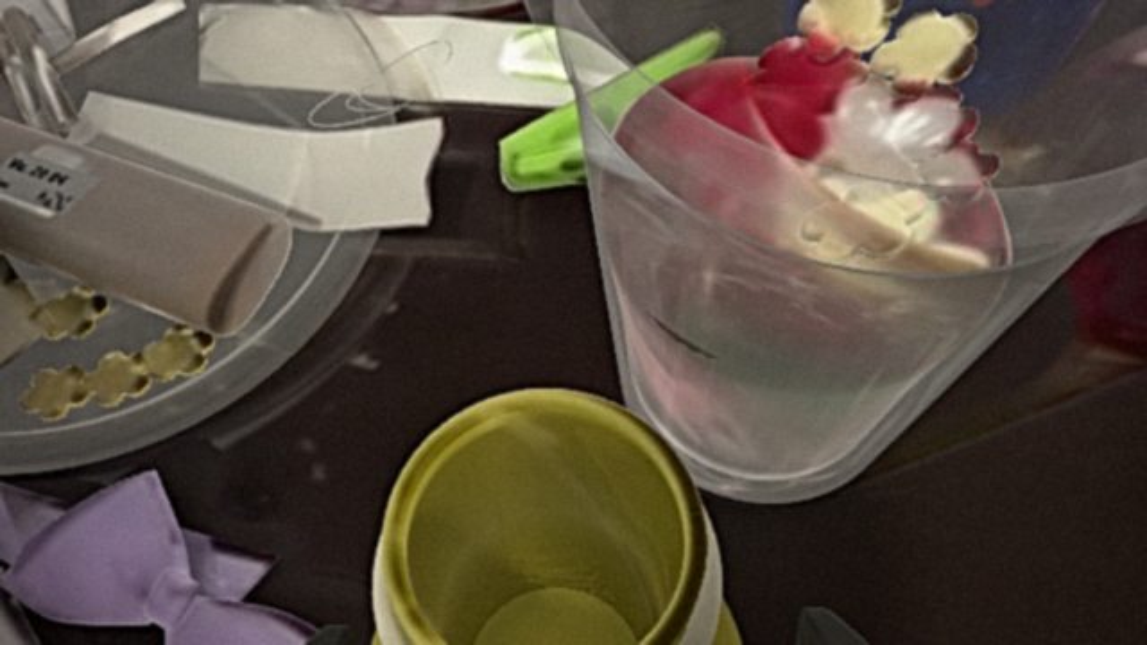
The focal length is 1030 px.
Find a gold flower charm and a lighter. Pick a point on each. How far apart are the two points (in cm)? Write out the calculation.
Gold flower charm: pixel (128, 375), depth ≈ 17.1 cm
Lighter: pixel (180, 264), depth ≈ 16.8 cm
Offset across the image ≈ 2.1 cm
Depth offset = 17.1 - 16.8 = 0.3 cm
Total distance = √(offset across the image² + depth offset²) = √(2.1² + 0.3²) = 2.1 cm
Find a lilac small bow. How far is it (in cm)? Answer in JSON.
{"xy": [192, 599], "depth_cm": 15.4}
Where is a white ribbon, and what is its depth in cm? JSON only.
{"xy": [393, 154], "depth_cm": 18.4}
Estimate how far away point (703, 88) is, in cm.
13.6
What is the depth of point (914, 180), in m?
0.13
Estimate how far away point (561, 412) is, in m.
0.10
